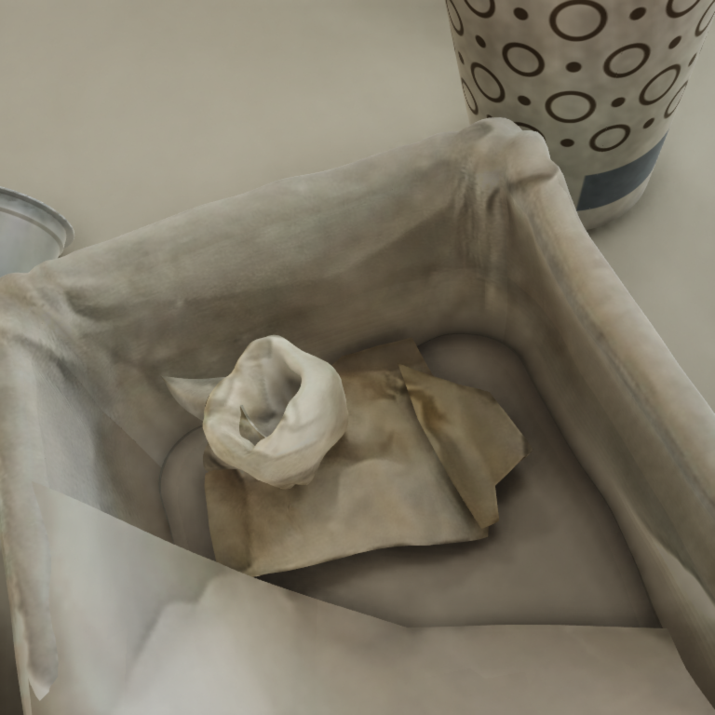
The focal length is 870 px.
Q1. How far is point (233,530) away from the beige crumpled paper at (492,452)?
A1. Estimated: 70 mm.

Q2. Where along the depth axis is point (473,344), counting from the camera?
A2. Somewhere near 262 mm.

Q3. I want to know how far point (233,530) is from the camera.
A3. I'd say 223 mm.

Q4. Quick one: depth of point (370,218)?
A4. Roughly 218 mm from the viewpoint.

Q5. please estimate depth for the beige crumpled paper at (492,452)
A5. It's 227 mm away.

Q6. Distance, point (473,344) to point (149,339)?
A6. Just about 96 mm.

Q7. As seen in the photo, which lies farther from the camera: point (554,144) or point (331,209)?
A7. Point (554,144) is the more distant one.

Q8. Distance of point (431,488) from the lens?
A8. Its depth is about 228 mm.

